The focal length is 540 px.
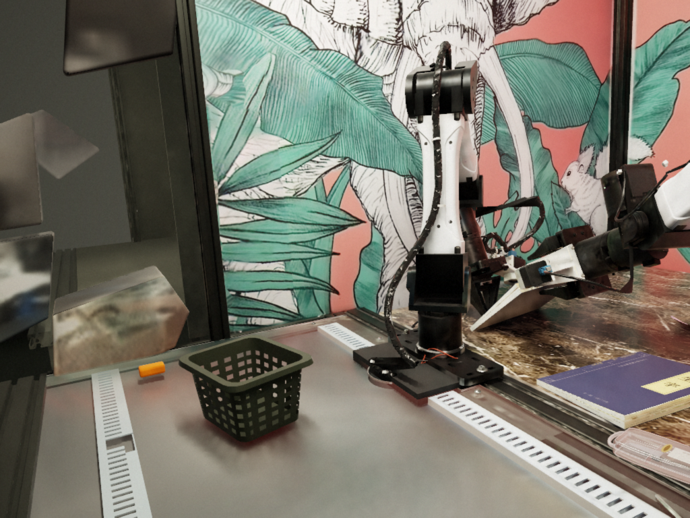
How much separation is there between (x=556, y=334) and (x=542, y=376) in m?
0.18

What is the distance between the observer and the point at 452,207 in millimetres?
749

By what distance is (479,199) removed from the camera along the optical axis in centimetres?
95.8

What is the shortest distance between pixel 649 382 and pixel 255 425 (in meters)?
0.47

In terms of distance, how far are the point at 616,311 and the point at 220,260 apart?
0.70m

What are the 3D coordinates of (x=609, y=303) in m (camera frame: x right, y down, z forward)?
(0.497, 0.084, 1.011)

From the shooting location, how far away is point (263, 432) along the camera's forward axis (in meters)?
0.60

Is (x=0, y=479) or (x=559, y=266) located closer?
(x=0, y=479)

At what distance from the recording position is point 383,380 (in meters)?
0.74

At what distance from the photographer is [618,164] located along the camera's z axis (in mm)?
1319

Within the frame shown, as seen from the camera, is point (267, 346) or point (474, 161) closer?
point (267, 346)

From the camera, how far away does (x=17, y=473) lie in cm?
58.1

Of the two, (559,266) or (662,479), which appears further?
(559,266)

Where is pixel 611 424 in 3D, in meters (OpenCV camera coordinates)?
(0.293, 0.182, 0.591)

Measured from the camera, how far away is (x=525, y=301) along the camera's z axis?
88.7 cm

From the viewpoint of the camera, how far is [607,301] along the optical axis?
40.47 inches

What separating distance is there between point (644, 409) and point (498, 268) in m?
0.38
